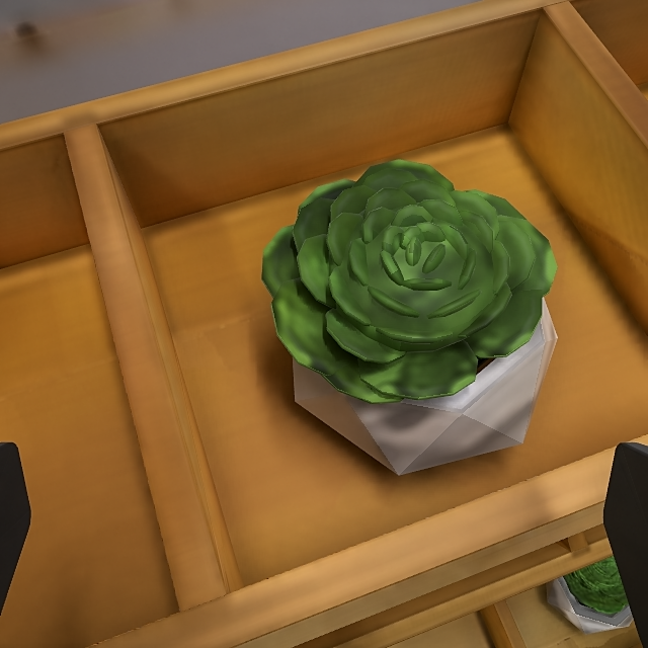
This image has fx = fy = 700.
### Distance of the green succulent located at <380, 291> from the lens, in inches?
The depth is 5.6 inches.

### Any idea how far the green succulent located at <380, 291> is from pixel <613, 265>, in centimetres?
Roughly 9.1 centimetres.

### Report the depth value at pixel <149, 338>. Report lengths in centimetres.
Looks like 14.3 centimetres.

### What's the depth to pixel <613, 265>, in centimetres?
Depth: 19.7 centimetres.

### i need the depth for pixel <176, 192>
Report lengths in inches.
It's about 8.0 inches away.

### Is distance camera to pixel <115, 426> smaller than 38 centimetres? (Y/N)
Y

